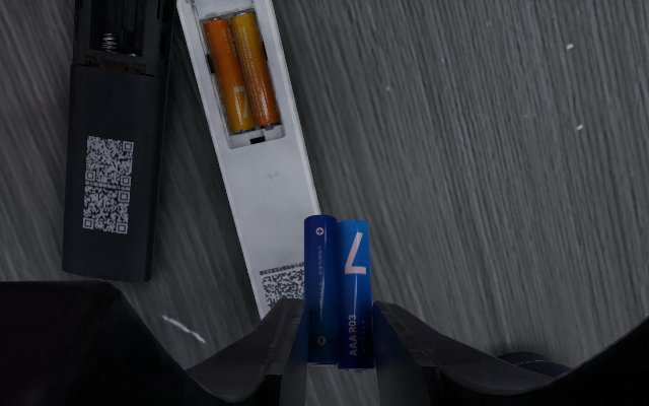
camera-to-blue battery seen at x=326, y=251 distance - 14 cm
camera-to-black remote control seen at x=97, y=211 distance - 21 cm
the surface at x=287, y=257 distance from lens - 20 cm
